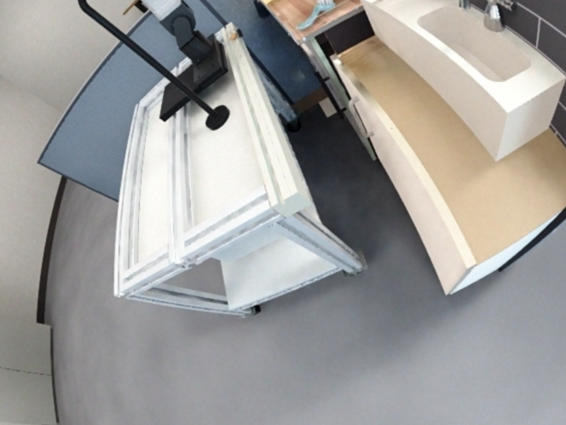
Q: Camera-to-open drawer at (459, 250) range? A rough figure will do. Don't use digits.
A: twenty-seven centimetres
Q: Depth estimate for pixel (131, 364), please. A rough figure will do. Don't use digits.
A: one hundred nine centimetres
Q: Would you say pixel (199, 380) or pixel (550, 296) is farther from the camera?
A: pixel (199, 380)
Q: I'd like the distance from the camera to pixel (233, 253). A rough figure will do. Don't use digits.
A: seventy-one centimetres
Q: I'd like the distance from the camera to pixel (172, 150). A rough figure will do. Don't use digits.
A: fifty-three centimetres
Q: Order pixel (231, 85) and pixel (207, 346) by distance to the camera: which is closest?
A: pixel (231, 85)
